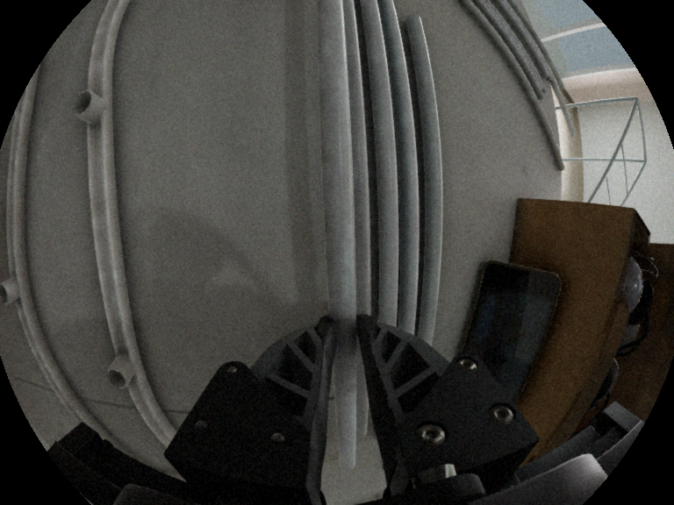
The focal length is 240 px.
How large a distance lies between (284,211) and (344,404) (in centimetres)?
10.8

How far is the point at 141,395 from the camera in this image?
10.3 centimetres

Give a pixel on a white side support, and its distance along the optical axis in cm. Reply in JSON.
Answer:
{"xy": [132, 379], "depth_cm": 10.0}

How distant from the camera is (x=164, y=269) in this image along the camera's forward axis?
10.8 cm

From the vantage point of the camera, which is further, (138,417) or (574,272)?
(574,272)

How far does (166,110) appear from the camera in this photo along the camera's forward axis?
9.1 centimetres

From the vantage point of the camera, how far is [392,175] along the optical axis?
0.129m

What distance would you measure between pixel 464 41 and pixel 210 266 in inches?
11.02

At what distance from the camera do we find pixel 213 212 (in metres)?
0.113

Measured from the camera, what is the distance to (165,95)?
8.9 centimetres

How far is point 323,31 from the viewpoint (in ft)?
0.227

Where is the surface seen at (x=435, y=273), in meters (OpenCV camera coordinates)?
(0.066, 0.014, 0.153)

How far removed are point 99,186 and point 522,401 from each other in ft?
1.193

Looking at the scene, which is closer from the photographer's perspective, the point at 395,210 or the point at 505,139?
the point at 395,210

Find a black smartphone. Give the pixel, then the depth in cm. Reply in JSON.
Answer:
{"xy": [515, 319], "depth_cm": 16.4}

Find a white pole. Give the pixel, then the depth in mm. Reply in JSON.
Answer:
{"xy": [339, 251], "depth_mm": 91}

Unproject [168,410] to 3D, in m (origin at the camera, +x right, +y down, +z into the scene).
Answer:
(-0.122, 0.114, 0.118)

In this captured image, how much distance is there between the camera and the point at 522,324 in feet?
0.525

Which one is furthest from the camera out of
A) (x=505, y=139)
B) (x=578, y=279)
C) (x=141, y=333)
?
(x=505, y=139)

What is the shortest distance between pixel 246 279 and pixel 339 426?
0.337 feet
